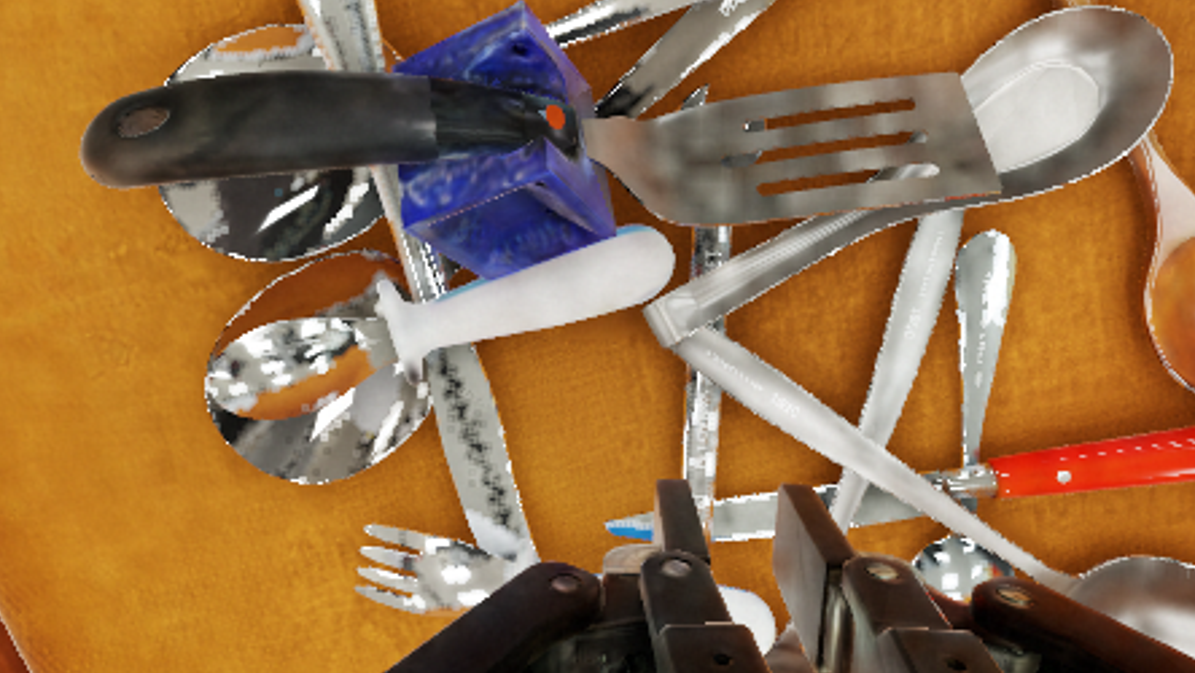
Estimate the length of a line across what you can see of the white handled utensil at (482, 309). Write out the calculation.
True size ≈ 13.3 cm
Endpoints: (207, 384), (675, 258)
Size in pixels = √((675 - 207)² + (384 - 258)²) = 485 px
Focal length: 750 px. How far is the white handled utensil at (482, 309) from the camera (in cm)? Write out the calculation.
Distance = focal length · true size / size in pixels = 750 · 13.3 / 485 = 20.6 cm
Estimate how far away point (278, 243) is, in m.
0.22
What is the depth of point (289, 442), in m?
0.24
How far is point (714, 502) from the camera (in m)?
0.25
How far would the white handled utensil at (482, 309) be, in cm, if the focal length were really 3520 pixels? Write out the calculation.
Distance = focal length · true size / size in pixels = 3520 · 13.3 / 485 = 96.5 cm
